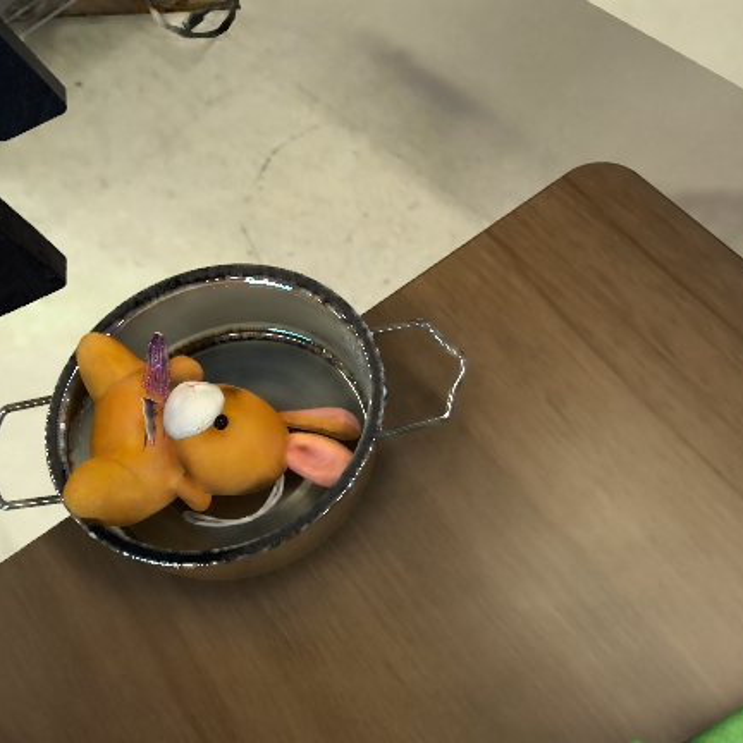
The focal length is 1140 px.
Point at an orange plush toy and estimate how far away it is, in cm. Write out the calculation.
Position in the image: (224, 430)
Edges: (91, 425), (347, 447)
Apparent size = sqrt((347 - 91)^2 + (447 - 425)^2) = 257 px
Physical size: about 7.4 cm
Depth = focal length * physical size / apparent size = 1140 * 7.4 / 257 = 32.8 cm
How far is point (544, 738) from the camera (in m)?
0.295
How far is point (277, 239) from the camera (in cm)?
129.6
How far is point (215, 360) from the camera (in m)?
0.368
